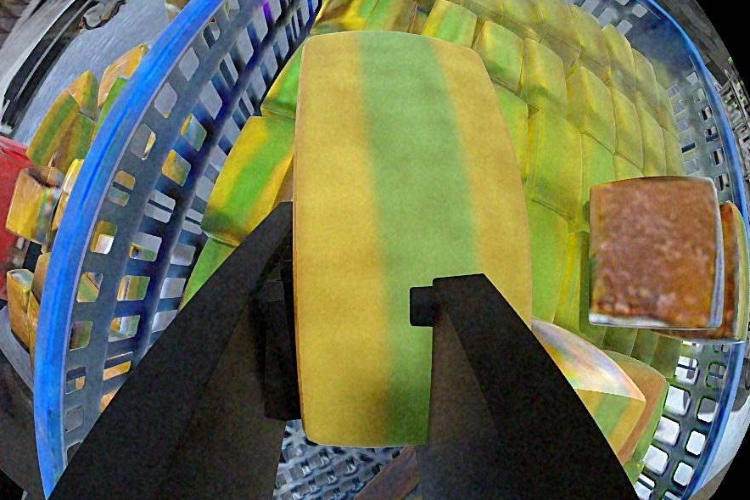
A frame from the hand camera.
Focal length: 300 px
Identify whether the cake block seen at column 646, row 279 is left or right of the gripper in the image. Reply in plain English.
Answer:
Compared with the jaws, the cake block seen at column 646, row 279 is off to the right.
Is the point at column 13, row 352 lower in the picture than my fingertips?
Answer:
Yes.
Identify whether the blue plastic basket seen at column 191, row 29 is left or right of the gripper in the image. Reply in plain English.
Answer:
Compared with the jaws, the blue plastic basket seen at column 191, row 29 is off to the left.
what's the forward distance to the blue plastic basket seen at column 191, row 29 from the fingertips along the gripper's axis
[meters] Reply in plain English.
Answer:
Projected onto the approach axis, the distance from the fingertips to the blue plastic basket seen at column 191, row 29 comes to 0.071 m.
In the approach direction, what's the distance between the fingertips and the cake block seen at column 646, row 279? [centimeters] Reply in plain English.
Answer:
The along-axis distance from the fingertips to the cake block seen at column 646, row 279 works out to 0.9 cm.
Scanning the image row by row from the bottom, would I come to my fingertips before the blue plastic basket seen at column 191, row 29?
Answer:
Yes.
